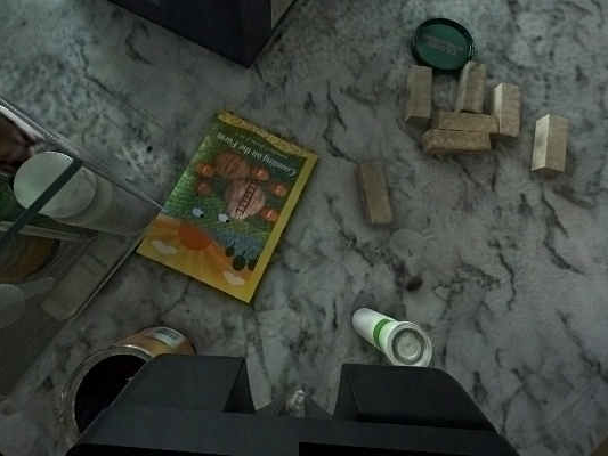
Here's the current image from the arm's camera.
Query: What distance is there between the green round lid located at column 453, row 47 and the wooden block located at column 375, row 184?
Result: I'd say 24.2 cm.
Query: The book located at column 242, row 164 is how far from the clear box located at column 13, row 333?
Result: 24.9 cm
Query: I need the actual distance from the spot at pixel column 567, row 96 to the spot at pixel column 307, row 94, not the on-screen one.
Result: Roughly 35.8 cm in a straight line.
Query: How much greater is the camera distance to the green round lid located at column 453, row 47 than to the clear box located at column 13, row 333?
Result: Just about 18.1 cm.
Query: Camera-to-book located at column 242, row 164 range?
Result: Approximately 25.5 cm.
